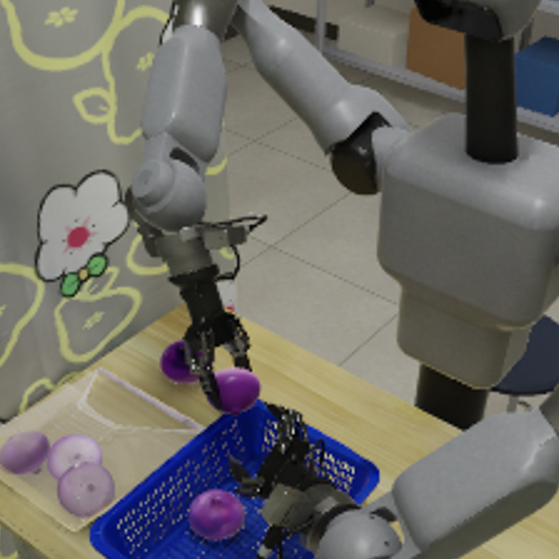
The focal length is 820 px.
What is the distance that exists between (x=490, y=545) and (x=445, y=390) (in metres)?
0.30

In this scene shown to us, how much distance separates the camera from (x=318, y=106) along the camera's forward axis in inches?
50.04

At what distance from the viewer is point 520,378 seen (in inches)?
72.84

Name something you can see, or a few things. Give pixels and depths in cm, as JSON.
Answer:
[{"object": "purple onion", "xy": [235, 390], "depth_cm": 112.7}]

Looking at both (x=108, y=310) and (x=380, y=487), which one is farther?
(x=108, y=310)

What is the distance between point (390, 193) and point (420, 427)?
406 millimetres

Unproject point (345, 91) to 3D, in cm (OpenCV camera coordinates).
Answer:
(10.2, -27.9, 127.7)

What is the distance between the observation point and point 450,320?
1.27 meters

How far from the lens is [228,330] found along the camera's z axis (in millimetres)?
1165

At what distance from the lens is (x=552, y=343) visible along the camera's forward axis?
194.6 centimetres

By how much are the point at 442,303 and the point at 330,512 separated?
0.48m

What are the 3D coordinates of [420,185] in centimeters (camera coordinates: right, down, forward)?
(20.0, -12.9, 117.2)

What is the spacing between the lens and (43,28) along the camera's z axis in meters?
1.21

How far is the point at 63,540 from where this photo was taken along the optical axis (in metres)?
1.18

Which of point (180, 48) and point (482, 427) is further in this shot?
point (180, 48)

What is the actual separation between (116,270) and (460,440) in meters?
0.83

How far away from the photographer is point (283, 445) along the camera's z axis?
1004mm

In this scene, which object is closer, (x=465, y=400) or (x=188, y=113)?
(x=188, y=113)
